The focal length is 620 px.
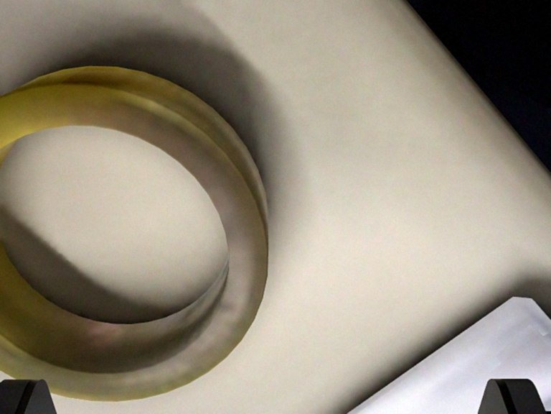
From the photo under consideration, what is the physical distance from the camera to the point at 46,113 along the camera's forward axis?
146 mm

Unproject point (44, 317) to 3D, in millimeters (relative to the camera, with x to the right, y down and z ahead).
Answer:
(-69, 33, 185)

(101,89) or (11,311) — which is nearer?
(101,89)

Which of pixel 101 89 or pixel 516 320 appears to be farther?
pixel 516 320

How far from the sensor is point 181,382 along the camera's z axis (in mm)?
174

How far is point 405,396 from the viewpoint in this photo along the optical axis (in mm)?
191

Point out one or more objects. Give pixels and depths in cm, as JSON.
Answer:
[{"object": "yellow tape roll", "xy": [97, 94], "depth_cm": 14.4}]

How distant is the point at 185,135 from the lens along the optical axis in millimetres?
148

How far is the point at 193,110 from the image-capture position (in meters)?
0.156

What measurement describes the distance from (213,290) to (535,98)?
0.663 meters

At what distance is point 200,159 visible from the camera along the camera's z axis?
0.492 feet

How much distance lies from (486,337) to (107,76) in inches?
5.09

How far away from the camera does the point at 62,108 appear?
0.476 feet

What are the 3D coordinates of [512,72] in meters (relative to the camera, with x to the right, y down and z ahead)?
(0.280, -0.159, 0.734)

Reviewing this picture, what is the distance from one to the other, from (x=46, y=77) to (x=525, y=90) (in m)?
0.704

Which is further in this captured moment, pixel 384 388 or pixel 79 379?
pixel 384 388

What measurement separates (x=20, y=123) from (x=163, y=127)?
34 millimetres

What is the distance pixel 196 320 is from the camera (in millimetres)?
180
